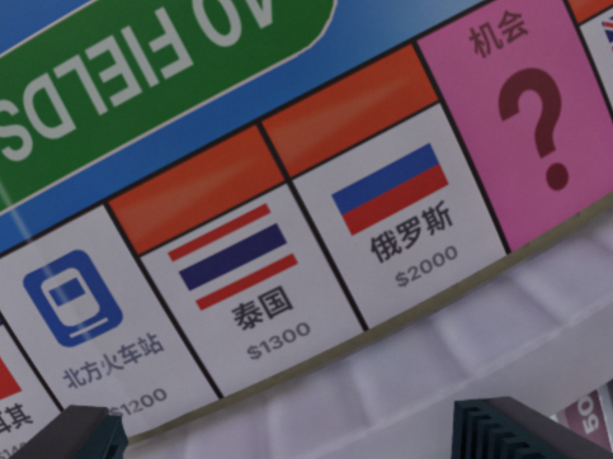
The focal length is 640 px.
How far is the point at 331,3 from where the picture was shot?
125mm

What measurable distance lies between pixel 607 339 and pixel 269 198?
76mm

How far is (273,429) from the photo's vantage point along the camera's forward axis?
133 millimetres

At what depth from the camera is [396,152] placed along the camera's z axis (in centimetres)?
13.4

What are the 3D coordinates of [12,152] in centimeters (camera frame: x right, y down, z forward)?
(-6.3, -1.5, 12.6)

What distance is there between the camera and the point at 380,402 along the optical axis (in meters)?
0.124

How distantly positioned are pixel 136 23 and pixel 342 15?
0.042 meters

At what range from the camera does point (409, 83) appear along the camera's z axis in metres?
0.130

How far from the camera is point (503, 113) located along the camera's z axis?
134mm

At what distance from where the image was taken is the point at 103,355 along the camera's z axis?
139mm

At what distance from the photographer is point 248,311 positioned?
0.459 feet

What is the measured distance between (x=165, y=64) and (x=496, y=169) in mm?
74

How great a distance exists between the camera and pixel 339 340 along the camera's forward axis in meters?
0.144

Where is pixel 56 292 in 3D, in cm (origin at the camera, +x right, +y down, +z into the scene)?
(-5.5, 1.5, 13.5)

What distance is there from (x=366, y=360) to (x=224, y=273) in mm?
37

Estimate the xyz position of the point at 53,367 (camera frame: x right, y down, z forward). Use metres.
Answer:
(-0.058, 0.033, 0.140)
